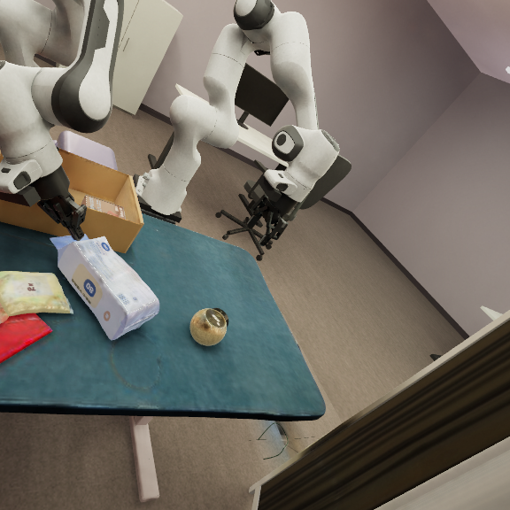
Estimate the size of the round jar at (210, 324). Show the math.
Physical span ~ 9.2 cm
Endpoints: (195, 340), (221, 314)
Apparent span = sqrt((221 - 195)**2 + (340 - 314)**2) = 37 px
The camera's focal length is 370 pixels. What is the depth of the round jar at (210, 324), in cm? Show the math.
Distance from the camera = focal length * physical span / apparent span = 370 * 9.2 / 37 = 92.0 cm
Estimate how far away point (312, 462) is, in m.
1.294
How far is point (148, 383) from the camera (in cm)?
74.6
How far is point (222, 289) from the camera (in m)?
1.172
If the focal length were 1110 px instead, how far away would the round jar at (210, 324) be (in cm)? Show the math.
Distance from the camera = focal length * physical span / apparent span = 1110 * 9.2 / 37 = 276.0 cm
